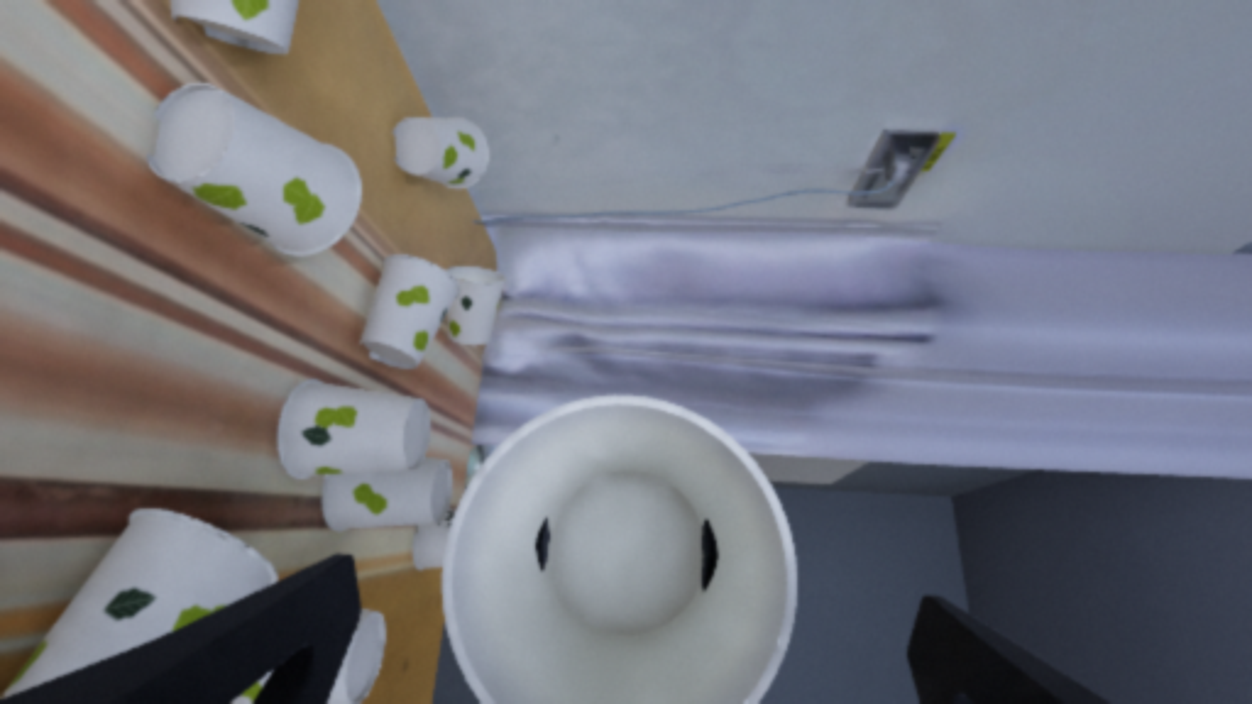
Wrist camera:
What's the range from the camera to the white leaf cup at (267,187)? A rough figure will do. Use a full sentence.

The range from the camera to the white leaf cup at (267,187) is 31 cm.

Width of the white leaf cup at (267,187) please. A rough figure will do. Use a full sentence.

A gripper closing on the white leaf cup at (267,187) needs an opening of about 6 cm.

